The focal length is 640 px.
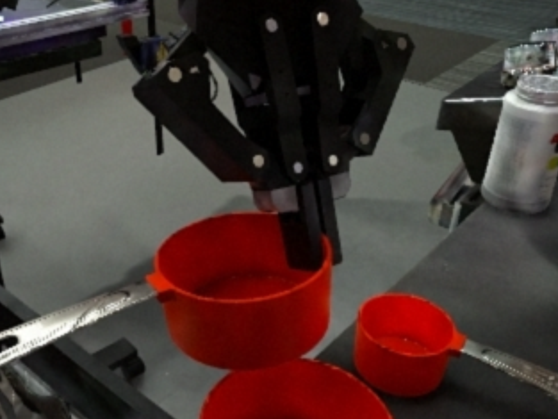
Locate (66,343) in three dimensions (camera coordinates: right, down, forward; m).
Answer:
(-0.165, 0.105, 0.482)

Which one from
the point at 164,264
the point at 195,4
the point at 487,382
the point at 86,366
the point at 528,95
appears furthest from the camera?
the point at 528,95

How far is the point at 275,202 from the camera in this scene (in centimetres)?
26.6

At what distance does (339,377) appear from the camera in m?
0.325

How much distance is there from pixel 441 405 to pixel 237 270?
0.148m

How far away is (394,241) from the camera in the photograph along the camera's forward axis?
206.1 centimetres

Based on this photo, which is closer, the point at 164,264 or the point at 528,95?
the point at 164,264

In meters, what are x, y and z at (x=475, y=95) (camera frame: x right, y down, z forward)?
(0.184, -0.109, 0.647)

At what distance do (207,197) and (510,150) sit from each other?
5.735ft

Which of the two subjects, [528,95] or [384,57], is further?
[528,95]

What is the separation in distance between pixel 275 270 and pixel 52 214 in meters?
1.918

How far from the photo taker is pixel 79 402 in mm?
490

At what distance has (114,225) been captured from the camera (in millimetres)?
2038

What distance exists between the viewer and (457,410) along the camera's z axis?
1.213 ft

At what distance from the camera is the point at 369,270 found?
1924 mm

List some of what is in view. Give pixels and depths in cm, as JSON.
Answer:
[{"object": "white bottle", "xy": [546, 138], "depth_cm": 51.9}, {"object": "small red measuring cup", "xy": [403, 337], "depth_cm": 41.3}]

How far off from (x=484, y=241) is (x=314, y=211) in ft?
0.928

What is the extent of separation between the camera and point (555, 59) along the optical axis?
24.51 inches
